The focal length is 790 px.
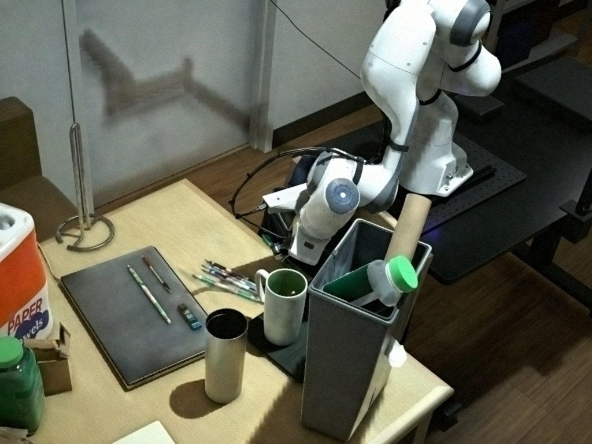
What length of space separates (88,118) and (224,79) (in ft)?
2.084

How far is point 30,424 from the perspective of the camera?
56.75 inches

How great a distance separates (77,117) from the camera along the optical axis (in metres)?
2.697

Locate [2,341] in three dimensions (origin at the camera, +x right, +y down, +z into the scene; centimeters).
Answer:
(-51.0, 20.8, 137.8)

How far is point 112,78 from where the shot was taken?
284.2 centimetres

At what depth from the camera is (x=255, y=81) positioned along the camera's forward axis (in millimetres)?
3365

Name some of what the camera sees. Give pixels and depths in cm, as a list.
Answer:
- silver holder (111, 225): 191.9 cm
- steel tumbler (219, 378): 150.6 cm
- dark grey laptop (149, 339): 163.7 cm
- grey bin (343, 330): 132.9 cm
- cardboard paper towel roll (410, 224): 139.6 cm
- white mug (286, 321): 161.2 cm

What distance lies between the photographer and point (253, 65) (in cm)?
333.0

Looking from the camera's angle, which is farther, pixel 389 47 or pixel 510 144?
pixel 510 144

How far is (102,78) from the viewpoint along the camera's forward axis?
281.3cm

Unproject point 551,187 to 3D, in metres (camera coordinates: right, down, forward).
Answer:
(0.708, -0.095, 2.199)

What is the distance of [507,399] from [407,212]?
56.13 inches

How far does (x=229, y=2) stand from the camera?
3043 millimetres

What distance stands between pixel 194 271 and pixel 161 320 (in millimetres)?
188

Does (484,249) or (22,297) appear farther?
(484,249)

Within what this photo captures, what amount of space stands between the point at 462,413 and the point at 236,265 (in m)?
1.083

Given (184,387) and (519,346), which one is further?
(519,346)

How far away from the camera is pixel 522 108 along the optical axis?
2.519 m
